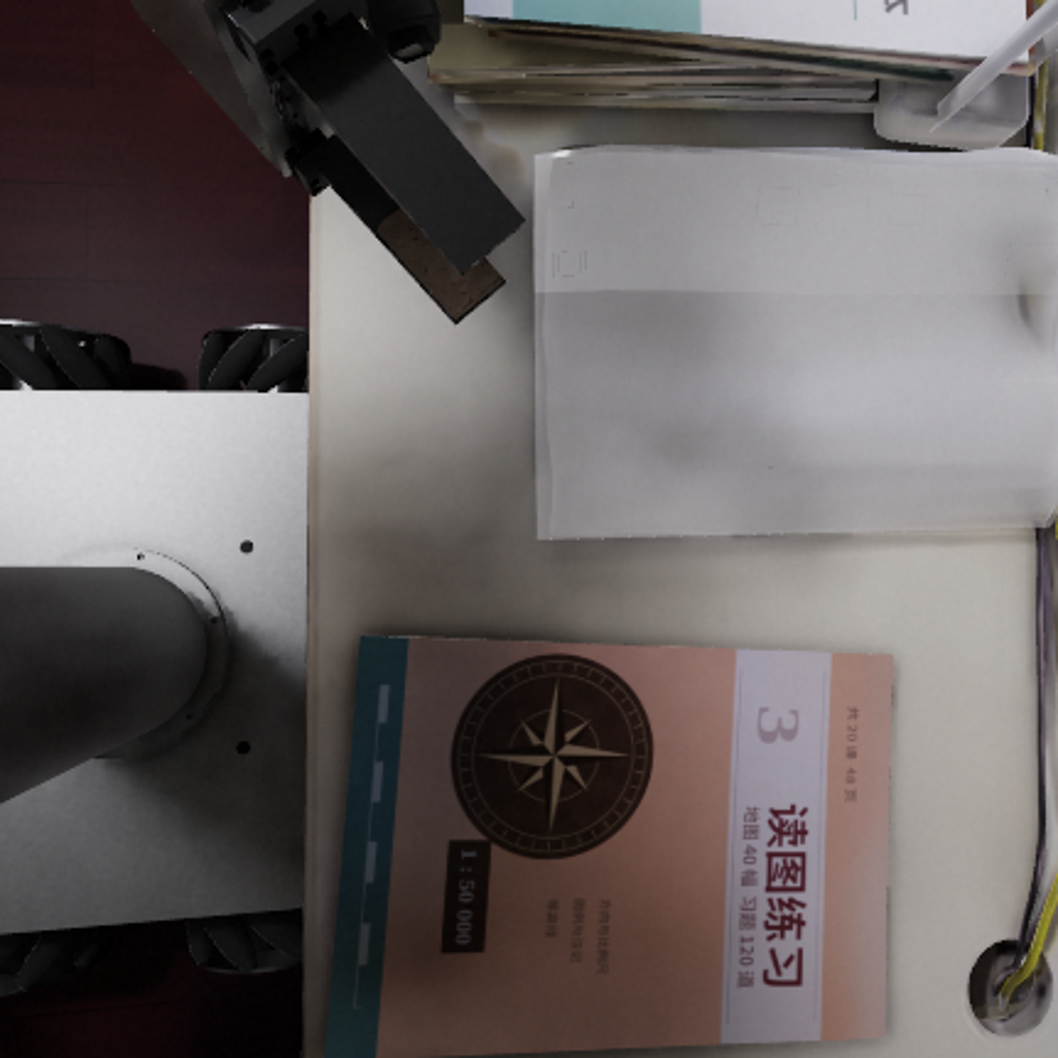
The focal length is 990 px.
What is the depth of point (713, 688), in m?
0.552
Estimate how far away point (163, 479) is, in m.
0.941
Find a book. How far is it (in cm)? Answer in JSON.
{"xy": [764, 72], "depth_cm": 56.6}
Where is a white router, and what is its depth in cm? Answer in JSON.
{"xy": [958, 114], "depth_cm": 57.8}
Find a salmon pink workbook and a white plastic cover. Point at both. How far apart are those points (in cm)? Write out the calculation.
Salmon pink workbook: at (556, 835), depth ≈ 52.8 cm
White plastic cover: at (872, 391), depth ≈ 57.5 cm
Gap in the image plane ≈ 29.9 cm
Depth gap = 57.5 - 52.8 = 4.7 cm
Straight-line distance = sqrt(gap in the image plane^2 + depth gap^2) = sqrt(29.9^2 + 4.7^2) = 30.3 cm
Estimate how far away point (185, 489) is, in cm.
94.4
